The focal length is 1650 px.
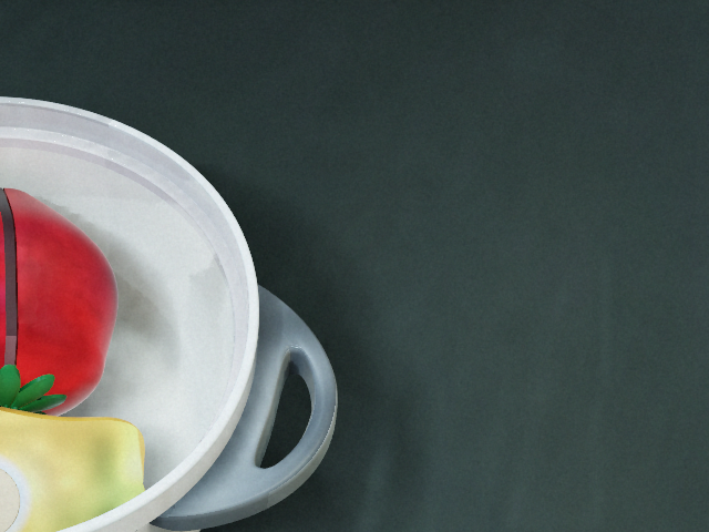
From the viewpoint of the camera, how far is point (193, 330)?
394mm

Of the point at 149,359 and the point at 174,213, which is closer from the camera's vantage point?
the point at 174,213

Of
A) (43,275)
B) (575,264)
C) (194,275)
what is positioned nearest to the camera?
(43,275)

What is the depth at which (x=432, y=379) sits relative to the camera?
406 mm

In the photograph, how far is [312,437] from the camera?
0.338 m

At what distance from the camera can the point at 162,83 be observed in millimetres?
458

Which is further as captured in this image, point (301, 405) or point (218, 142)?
point (218, 142)

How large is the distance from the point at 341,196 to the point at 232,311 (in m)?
0.089

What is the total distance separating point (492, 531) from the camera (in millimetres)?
382

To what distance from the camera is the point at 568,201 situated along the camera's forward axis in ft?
1.455

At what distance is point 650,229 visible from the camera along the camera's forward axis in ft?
1.442

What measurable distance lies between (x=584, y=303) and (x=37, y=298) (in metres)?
0.146

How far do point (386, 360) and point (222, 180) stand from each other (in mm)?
70

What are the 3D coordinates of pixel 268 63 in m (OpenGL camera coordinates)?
(-0.024, 0.057, -0.465)

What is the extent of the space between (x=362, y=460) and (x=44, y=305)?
0.087 m

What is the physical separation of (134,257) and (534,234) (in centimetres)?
10.7

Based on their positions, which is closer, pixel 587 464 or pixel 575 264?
pixel 587 464

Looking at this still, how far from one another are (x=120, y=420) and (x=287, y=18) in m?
0.158

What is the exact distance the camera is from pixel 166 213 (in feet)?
1.237

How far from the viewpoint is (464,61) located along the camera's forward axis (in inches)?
18.57

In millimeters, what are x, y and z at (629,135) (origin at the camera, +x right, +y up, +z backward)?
(77, 36, -459)

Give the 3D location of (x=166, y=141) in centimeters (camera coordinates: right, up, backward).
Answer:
(-5.1, 3.4, -44.5)

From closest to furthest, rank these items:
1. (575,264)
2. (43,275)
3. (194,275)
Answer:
(43,275) < (194,275) < (575,264)
